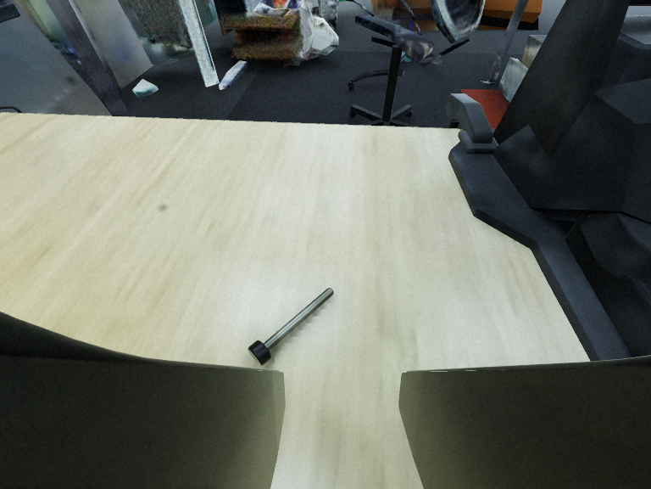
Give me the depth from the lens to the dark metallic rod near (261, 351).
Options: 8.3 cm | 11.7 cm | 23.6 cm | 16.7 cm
11.7 cm
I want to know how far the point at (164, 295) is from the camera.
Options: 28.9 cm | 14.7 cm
14.7 cm
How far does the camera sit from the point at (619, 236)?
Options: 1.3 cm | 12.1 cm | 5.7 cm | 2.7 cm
12.1 cm
